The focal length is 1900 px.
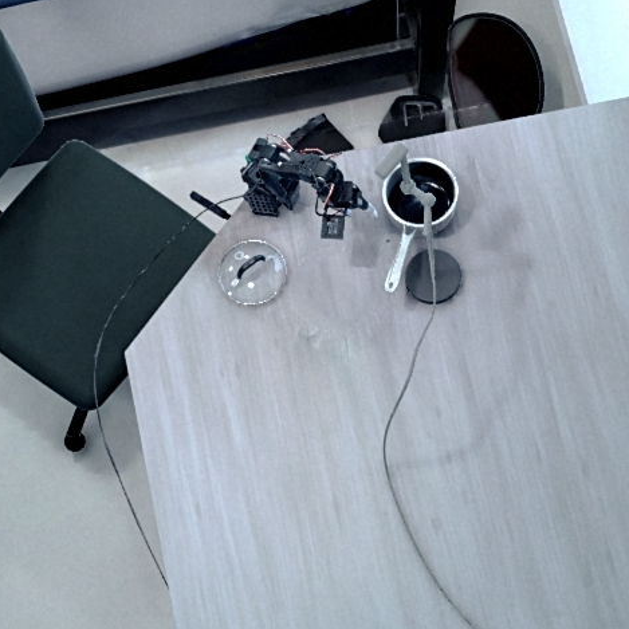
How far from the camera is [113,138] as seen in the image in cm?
488.7

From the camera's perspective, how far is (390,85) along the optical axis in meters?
4.889

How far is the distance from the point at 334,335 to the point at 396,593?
553mm

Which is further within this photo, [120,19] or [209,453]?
[120,19]

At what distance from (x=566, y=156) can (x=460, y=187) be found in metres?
0.234

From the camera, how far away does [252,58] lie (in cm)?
472.8

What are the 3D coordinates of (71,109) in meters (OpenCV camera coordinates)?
(-0.604, -0.510, 4.715)

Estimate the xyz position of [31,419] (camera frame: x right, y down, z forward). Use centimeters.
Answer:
(-70.1, 25.9, 469.6)

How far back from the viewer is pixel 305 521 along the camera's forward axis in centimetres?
379.1

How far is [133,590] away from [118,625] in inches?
3.51

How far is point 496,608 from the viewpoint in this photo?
3700 mm

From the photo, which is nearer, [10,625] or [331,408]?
[331,408]

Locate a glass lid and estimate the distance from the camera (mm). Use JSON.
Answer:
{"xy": [258, 268], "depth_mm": 3962}

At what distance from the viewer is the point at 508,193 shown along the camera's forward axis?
4.003 metres

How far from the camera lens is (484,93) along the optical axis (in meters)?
4.771

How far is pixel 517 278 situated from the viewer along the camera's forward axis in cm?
393.5

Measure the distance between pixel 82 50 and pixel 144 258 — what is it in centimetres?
68.0
